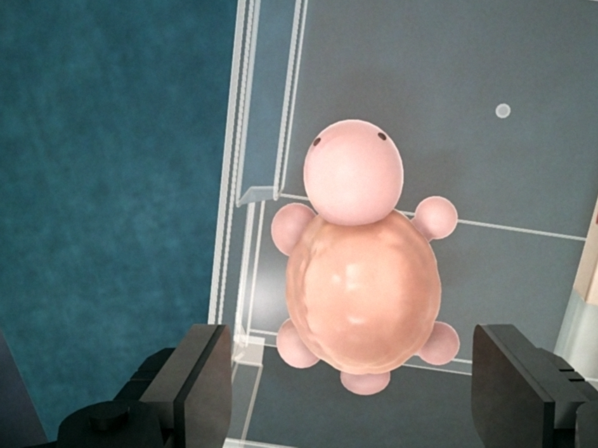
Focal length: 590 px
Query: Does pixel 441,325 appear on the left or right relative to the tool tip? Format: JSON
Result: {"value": "right"}
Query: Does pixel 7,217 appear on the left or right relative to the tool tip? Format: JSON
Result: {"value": "left"}
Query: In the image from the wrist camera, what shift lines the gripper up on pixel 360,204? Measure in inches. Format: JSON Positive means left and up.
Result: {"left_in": -0.2, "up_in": 1.1}
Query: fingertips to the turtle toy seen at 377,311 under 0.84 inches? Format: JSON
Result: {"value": false}
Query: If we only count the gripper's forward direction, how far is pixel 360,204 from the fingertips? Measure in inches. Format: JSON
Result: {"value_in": 2.0}
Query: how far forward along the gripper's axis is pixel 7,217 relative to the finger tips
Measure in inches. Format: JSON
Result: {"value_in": 3.8}
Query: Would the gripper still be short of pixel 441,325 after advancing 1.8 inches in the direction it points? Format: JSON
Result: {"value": true}
